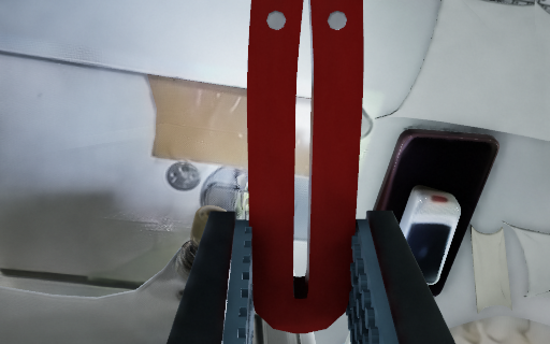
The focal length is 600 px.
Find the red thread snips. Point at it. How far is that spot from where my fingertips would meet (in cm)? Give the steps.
Where the fingertips would meet: at (300, 273), depth: about 11.3 cm
Red thread snips: at (273, 28), depth: about 9.3 cm
Ahead = object depth - fingertip depth = 9.3 - 11.3 = -2.0 cm
Right of the fingertips: about -0.5 cm
Down from the fingertips: about -4.1 cm
Straight-line distance = sqrt(ahead^2 + right^2 + down^2) = sqrt((-2.0)^2 + (-0.5)^2 + (-4.1)^2) = 4.6 cm
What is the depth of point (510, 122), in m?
0.428
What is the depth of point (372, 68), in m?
0.401
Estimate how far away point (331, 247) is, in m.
0.108
